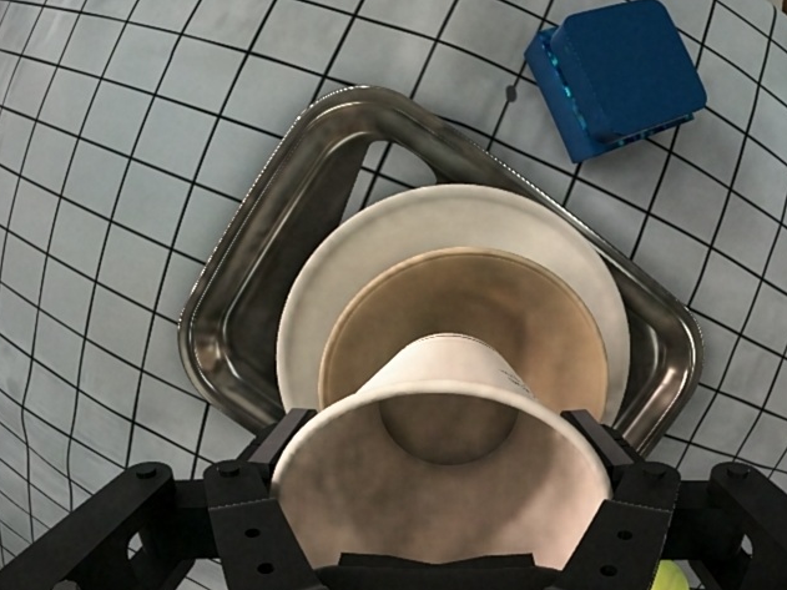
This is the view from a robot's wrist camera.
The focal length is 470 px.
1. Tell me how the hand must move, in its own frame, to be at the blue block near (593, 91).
Right by 64 millimeters, up by 120 millimeters, forward by 61 millimeters
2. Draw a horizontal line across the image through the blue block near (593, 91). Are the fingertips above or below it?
Below
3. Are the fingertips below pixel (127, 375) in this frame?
Yes
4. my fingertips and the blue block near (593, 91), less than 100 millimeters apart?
No
